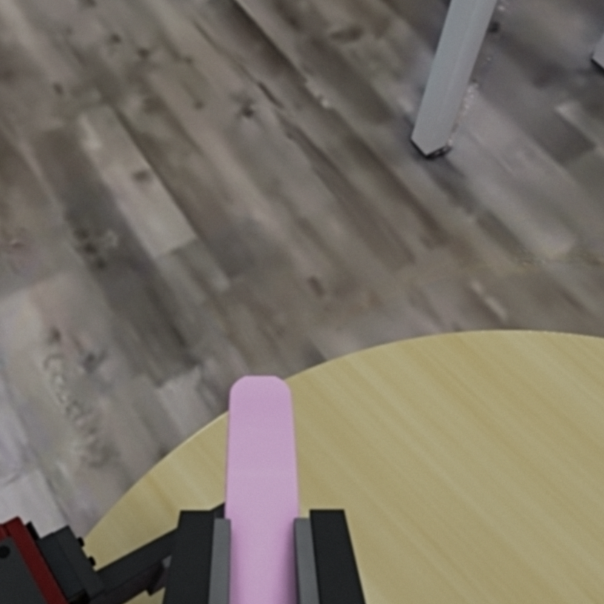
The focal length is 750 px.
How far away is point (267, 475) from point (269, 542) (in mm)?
14

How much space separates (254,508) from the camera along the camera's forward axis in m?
0.15

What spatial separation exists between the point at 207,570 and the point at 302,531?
0.78 inches

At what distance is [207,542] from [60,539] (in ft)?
0.49

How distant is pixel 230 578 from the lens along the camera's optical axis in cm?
13.7

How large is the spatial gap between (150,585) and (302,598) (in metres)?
0.18

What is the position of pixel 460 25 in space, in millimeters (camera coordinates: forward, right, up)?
(1195, 256, 448)

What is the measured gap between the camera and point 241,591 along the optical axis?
13.6cm

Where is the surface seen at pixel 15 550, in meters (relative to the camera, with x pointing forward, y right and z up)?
(0.252, -0.097, -0.083)

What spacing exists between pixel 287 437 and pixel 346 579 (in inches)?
1.52

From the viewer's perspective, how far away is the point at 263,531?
0.14m

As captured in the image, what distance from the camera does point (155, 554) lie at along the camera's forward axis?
0.28m

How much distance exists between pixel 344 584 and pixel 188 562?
0.03m

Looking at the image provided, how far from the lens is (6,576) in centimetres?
24.6

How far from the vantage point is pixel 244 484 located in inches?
5.93

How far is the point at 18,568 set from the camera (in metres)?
0.25

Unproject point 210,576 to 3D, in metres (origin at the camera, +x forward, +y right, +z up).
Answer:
(0.128, -0.016, -0.046)

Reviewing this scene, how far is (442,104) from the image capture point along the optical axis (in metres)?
1.34
